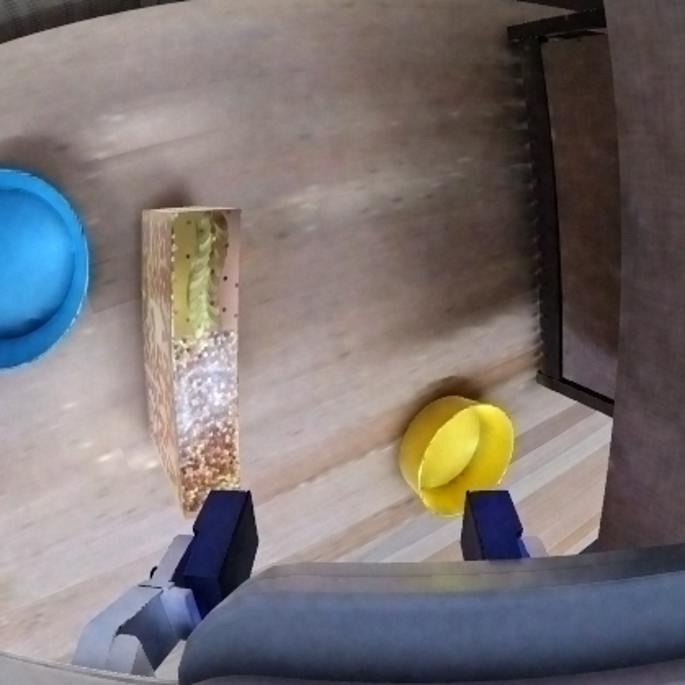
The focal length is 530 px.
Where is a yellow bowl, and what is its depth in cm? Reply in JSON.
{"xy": [434, 455], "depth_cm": 52.0}
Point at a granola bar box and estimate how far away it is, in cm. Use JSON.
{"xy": [203, 340], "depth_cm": 24.6}
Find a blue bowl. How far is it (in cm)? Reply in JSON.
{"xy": [33, 270], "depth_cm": 28.3}
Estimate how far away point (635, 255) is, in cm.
18.4
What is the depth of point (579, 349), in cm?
50.0
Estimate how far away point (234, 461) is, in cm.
27.5
